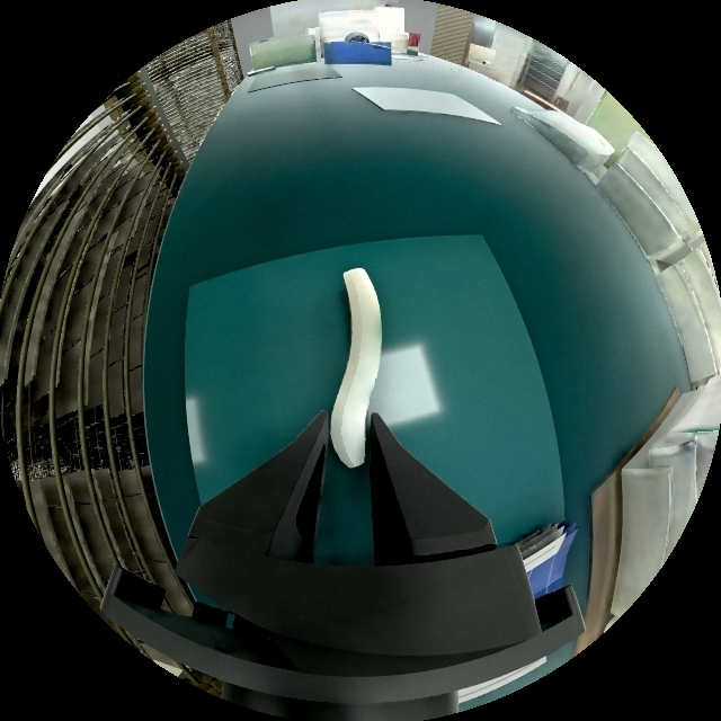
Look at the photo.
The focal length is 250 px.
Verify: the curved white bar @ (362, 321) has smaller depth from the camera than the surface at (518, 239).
yes
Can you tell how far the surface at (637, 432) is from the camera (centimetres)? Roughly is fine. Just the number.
13
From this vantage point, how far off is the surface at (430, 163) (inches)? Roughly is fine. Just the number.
8
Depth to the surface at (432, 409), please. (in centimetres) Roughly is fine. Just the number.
13
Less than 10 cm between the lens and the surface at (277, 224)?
no
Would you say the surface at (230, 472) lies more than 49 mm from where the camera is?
yes
